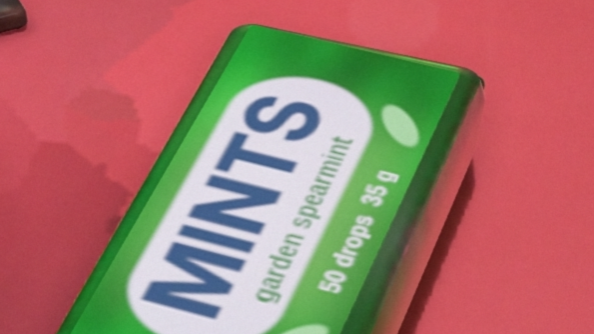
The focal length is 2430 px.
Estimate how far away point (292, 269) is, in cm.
33.5
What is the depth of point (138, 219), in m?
0.343
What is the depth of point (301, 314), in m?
0.329
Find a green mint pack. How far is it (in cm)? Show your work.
Position in the image: (267, 257)
Edge pixels: (124, 211), (399, 328)
Size in pixels = √((399 − 124)² + (328 − 211)²) = 299 px
Physical size ≈ 4.3 cm
Depth = focal length × physical size / size in pixels = 2430 × 4.3 / 299 = 34.9 cm
